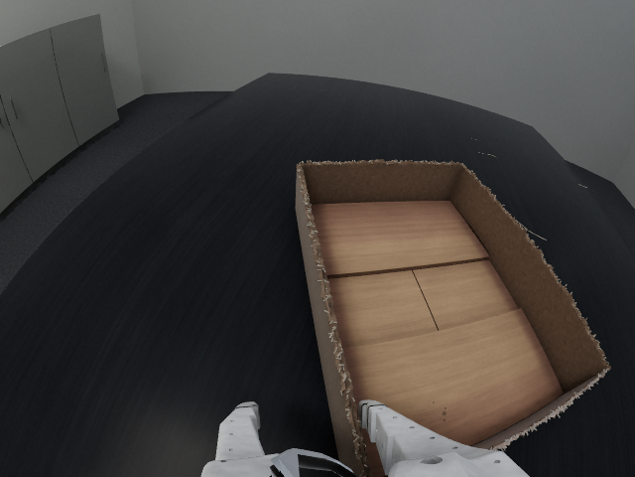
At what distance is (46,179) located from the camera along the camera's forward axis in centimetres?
112.9

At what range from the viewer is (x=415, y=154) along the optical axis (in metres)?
0.368

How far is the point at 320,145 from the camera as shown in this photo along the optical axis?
36.6cm

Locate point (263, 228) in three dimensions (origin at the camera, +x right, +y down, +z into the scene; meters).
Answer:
(-0.047, -0.009, 0.245)

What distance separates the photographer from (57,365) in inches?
5.18

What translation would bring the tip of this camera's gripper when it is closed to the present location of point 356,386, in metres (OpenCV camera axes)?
(0.017, 0.009, 0.036)

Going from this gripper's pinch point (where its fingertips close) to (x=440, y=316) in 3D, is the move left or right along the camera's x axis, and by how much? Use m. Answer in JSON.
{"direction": "right", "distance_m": 0.081}

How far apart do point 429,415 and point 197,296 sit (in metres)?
0.169

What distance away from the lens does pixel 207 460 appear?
0.113 meters

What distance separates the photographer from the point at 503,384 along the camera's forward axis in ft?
0.461

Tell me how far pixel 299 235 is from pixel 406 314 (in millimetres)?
109

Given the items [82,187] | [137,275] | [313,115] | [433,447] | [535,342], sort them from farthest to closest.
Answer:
[82,187] > [313,115] > [137,275] > [535,342] > [433,447]

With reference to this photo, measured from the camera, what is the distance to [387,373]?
151 millimetres

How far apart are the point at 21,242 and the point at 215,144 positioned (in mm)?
1231

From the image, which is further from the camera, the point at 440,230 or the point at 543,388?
the point at 440,230

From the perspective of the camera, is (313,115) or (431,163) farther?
(313,115)

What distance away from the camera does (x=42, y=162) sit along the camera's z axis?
3.478 feet

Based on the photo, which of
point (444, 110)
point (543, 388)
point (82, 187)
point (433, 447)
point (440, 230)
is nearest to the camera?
point (433, 447)

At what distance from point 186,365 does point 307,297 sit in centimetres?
9.4

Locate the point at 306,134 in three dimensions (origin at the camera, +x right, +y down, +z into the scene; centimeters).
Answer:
(-1.6, -14.7, 39.0)

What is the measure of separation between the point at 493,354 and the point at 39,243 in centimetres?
140.3

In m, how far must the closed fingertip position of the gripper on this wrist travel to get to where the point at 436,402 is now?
0.072

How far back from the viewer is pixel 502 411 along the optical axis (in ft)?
0.418

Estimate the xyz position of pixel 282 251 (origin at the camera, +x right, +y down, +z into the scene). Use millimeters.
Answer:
(-28, 11, 226)

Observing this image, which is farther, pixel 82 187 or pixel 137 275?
pixel 82 187

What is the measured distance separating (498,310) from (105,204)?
397 mm

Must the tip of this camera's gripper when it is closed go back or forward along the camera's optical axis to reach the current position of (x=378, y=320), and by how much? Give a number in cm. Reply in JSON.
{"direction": "forward", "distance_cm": 7.1}
